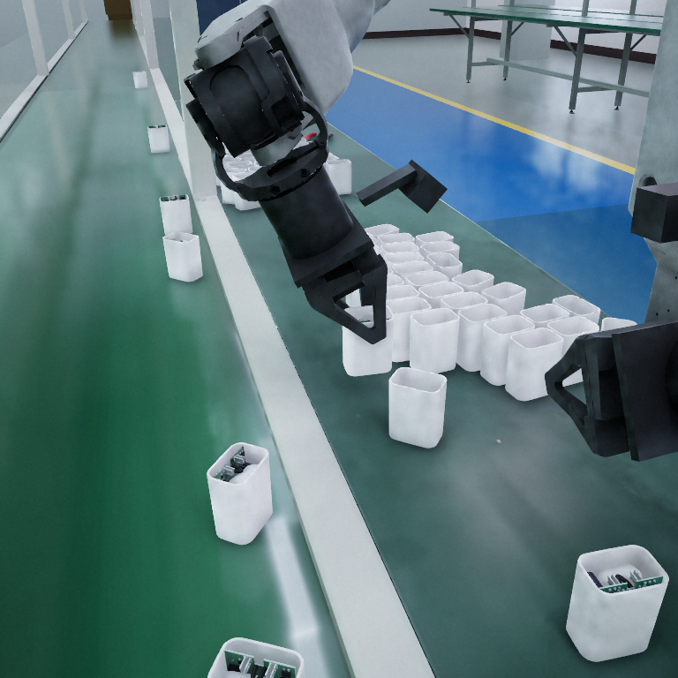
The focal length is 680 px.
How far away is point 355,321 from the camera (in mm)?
557

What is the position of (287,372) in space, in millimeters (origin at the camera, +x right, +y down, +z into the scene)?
(-50, 33, 655)

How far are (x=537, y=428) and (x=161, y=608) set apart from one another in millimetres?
327

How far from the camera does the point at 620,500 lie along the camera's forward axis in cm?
48.9

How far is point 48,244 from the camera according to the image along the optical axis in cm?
100.4

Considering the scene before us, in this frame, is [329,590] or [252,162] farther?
[252,162]

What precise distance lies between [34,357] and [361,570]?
446 millimetres

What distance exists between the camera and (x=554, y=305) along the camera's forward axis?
65.0cm

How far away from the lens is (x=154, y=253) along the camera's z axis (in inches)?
37.89

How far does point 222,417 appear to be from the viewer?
1.974 feet

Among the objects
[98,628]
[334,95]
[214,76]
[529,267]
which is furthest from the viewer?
[529,267]

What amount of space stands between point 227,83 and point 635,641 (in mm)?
422

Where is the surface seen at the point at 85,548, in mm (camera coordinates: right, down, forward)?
(-175, 144, 466)

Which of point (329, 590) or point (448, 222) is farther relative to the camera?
point (448, 222)

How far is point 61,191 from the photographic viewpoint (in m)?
1.260

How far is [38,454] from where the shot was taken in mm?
560

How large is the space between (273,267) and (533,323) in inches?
15.26
